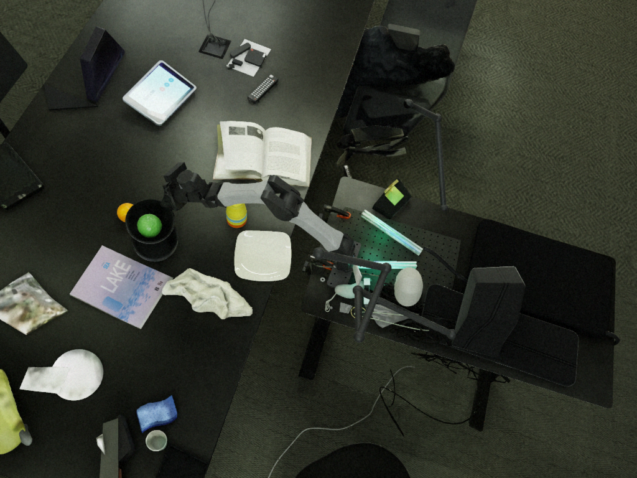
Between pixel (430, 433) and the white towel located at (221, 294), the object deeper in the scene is pixel (430, 433).
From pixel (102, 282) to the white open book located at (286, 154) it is 0.86 m.
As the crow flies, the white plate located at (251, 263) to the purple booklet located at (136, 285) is 0.42 m.
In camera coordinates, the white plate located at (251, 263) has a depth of 2.23 m.
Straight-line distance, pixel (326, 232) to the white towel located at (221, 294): 0.45 m.
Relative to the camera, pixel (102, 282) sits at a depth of 2.14 m.
